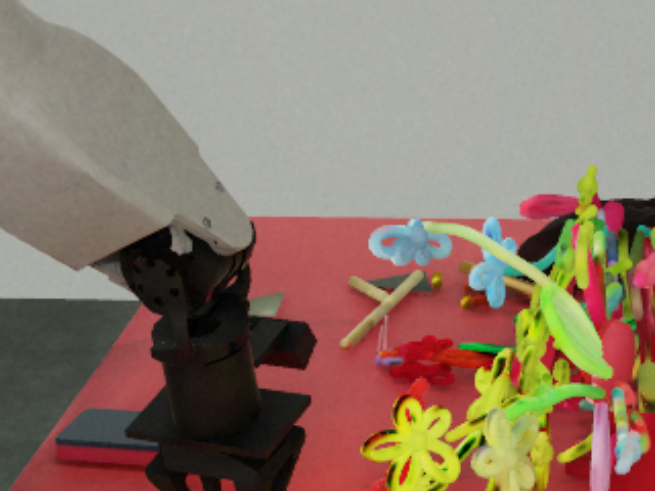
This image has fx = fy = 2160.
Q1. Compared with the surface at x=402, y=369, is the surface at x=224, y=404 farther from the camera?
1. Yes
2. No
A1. 2.

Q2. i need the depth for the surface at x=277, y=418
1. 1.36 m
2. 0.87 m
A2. 1.

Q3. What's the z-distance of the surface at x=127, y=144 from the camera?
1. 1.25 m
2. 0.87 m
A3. 1.

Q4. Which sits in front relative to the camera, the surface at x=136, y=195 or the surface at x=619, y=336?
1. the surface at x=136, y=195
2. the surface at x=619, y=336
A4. 2.

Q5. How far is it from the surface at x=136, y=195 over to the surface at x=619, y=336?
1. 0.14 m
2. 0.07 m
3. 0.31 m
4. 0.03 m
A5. 3.

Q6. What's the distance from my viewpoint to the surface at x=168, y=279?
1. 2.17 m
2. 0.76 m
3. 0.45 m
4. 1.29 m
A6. 4.

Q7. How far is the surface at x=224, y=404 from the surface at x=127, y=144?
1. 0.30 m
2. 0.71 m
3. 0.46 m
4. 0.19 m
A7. 4.

